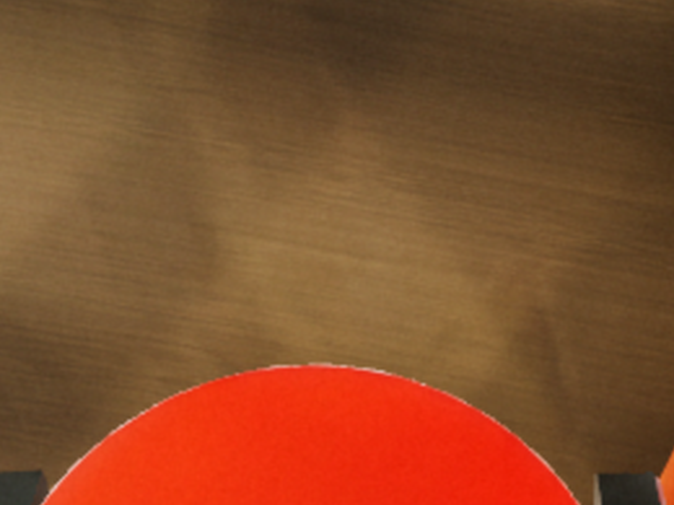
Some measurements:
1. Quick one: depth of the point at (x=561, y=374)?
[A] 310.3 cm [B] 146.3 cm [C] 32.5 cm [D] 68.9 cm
C
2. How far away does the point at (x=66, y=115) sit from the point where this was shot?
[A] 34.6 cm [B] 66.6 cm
A
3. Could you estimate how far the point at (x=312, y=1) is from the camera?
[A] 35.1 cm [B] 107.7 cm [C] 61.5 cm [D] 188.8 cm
A
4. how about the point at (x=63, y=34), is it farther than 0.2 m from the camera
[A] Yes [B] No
A
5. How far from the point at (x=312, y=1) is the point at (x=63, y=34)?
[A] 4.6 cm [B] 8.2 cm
A
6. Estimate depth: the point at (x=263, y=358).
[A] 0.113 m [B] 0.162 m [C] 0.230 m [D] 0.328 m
D
